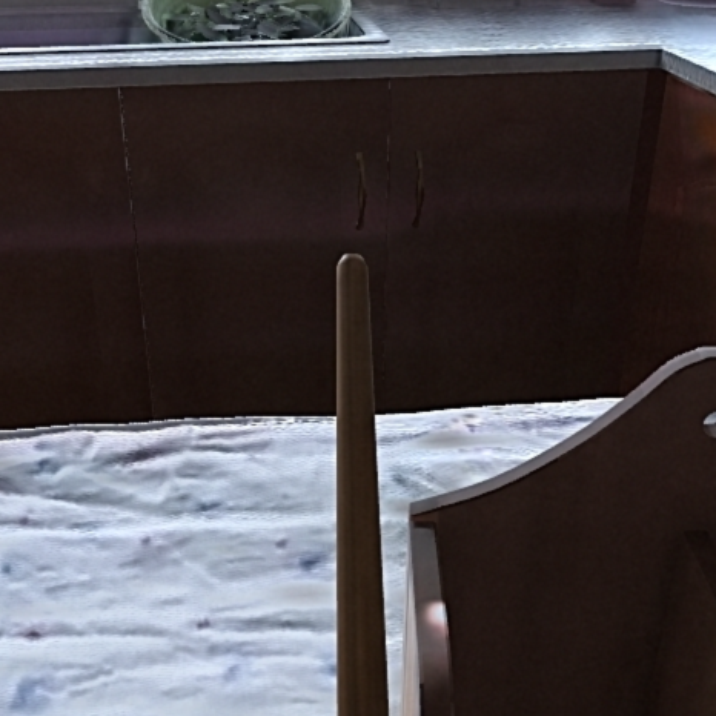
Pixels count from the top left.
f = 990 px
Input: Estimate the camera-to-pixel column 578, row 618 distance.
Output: ~10.3 inches
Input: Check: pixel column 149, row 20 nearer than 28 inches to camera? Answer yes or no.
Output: No
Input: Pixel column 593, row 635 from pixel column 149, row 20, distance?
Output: ~52.6 inches
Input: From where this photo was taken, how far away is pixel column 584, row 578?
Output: ~10.1 inches
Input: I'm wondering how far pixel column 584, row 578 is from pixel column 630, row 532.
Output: ~0.7 inches
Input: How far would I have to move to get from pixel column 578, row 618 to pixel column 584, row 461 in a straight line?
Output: ~1.9 inches
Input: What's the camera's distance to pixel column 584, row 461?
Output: ~9.4 inches
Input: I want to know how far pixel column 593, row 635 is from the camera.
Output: ~10.4 inches
